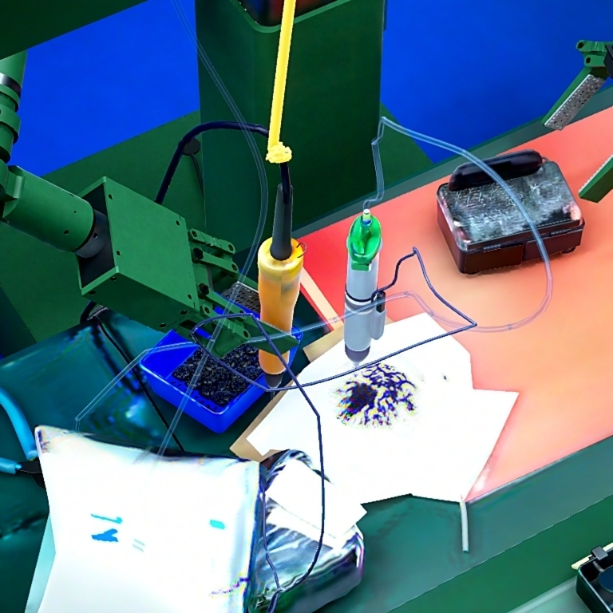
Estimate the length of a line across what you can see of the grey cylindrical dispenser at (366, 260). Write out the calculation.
Physical size ≈ 2.4 cm
Opposite edges: (348, 260), (378, 261)
Size in the image = √((378 − 348)² + (261 − 260)²) = 30 px
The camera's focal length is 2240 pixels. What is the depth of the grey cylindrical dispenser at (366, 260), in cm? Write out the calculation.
Depth = focal length × physical size / size in the image = 2240 × 2.4 / 30 = 179.2 cm
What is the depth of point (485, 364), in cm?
201.5
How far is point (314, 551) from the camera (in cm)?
183.0
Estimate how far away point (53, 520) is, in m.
1.805
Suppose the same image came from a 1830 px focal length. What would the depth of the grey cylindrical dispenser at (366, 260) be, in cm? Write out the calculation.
Depth = focal length × physical size / size in the image = 1830 × 2.4 / 30 = 146.4 cm
